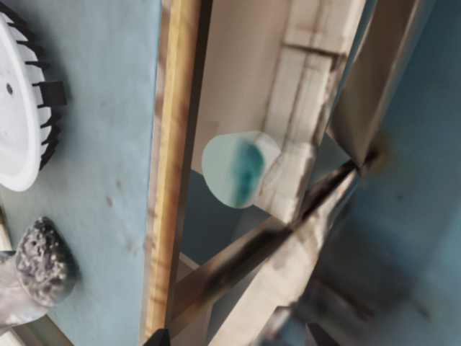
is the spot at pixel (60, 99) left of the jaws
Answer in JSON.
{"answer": true}

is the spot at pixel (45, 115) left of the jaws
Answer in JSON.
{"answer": true}

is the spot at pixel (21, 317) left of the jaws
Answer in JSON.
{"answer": true}

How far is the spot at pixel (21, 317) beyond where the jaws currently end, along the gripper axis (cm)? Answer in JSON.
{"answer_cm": 20}

